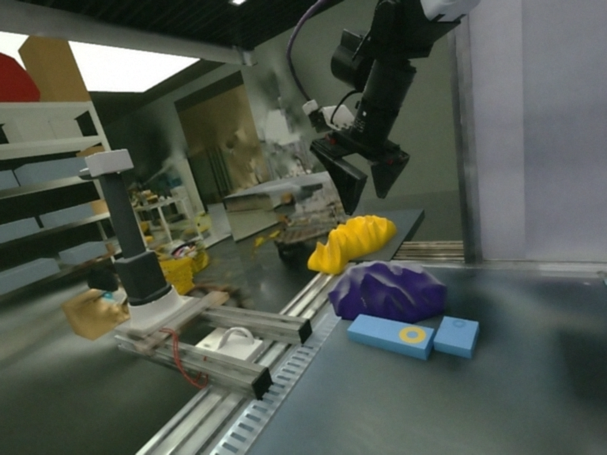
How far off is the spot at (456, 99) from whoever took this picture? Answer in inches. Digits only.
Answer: 19.0
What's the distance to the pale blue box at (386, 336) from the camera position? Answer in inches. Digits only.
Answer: 15.6
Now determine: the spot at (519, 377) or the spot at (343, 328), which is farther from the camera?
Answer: spot at (343, 328)
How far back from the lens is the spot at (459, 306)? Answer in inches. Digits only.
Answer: 17.7
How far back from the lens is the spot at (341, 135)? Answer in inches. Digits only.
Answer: 17.4
